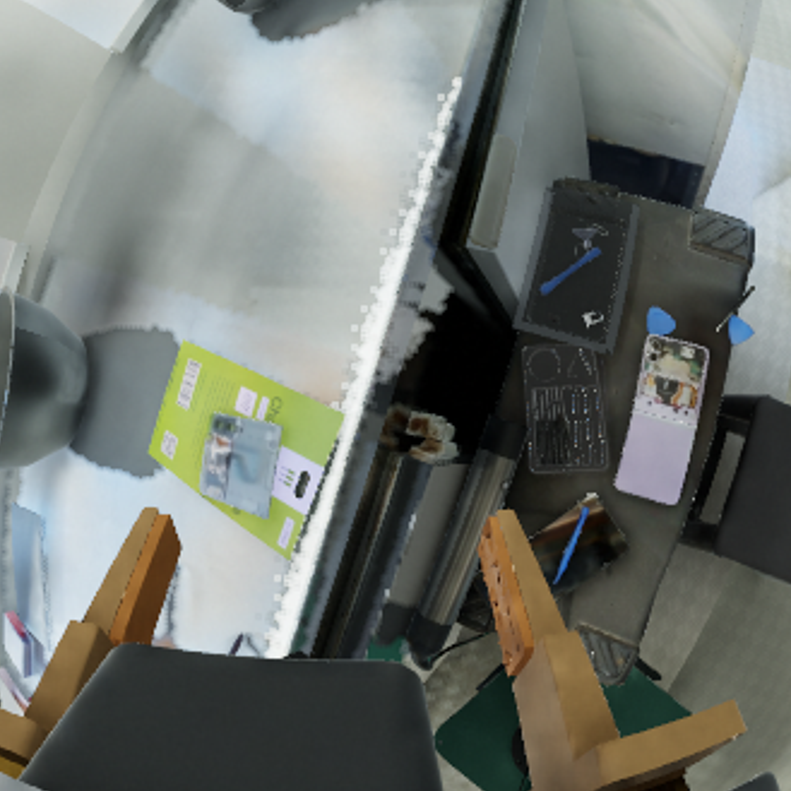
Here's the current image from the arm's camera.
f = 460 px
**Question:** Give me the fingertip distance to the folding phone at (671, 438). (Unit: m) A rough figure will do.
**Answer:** ~0.43 m.

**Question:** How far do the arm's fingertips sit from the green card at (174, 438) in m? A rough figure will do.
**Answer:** ~0.32 m.

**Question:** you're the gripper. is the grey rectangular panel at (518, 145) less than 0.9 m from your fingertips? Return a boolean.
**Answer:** True

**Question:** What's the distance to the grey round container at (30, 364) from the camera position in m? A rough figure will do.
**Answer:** ~0.38 m.

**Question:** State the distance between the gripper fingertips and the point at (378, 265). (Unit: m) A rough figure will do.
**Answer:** ~0.23 m.

